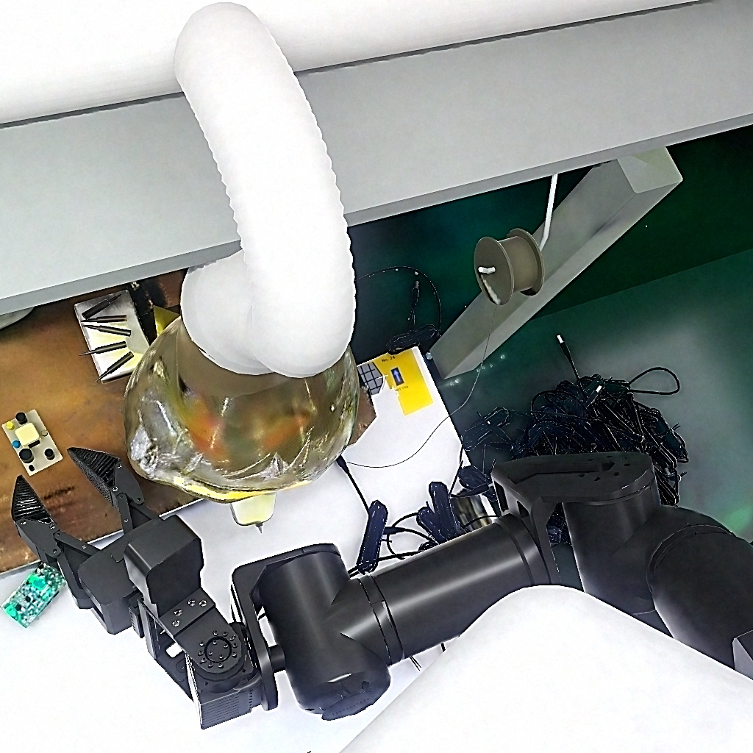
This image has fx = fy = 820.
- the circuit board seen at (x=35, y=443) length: 2.3 inches
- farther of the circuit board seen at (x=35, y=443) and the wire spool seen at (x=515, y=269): the circuit board
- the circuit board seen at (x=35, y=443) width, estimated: 1.3 inches
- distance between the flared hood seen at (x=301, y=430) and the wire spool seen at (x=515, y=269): 8.1 inches
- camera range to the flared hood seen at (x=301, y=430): 25.2 inches
